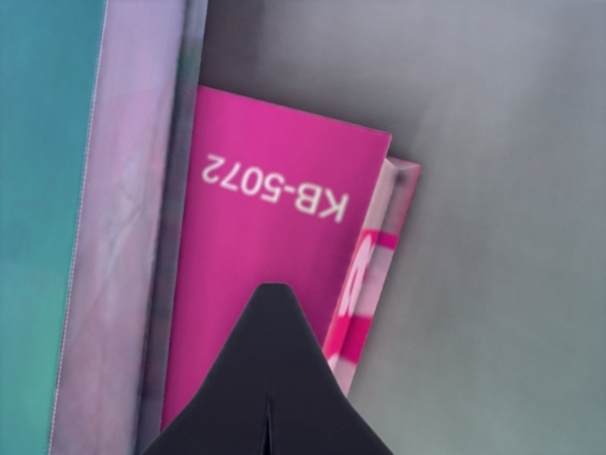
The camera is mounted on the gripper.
Pixel <315, 365> further away than pixel <7, 291>?
No
Calculate the distance from pixel <194, 278> to pixel <29, 189>. Measure in centimetres.
3.8
Pixel <247, 436> or pixel <194, 278>: which one is farther away from the camera?
pixel <194, 278>
